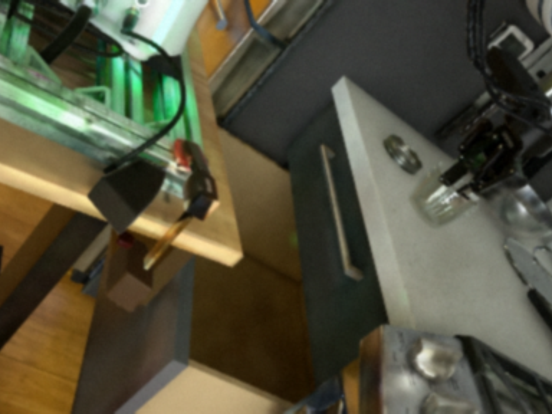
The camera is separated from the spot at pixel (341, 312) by 36.7 in.
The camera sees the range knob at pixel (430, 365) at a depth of 26.8 in.
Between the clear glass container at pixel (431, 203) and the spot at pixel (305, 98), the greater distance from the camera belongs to the spot at pixel (305, 98).
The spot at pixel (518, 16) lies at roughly 47.7 in from the camera.
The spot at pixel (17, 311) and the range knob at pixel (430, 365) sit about 28.2 in from each other.
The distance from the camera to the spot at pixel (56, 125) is 22.6 in.
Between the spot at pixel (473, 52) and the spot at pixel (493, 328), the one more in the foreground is the spot at pixel (473, 52).
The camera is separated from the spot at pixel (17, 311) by 41.5 in.
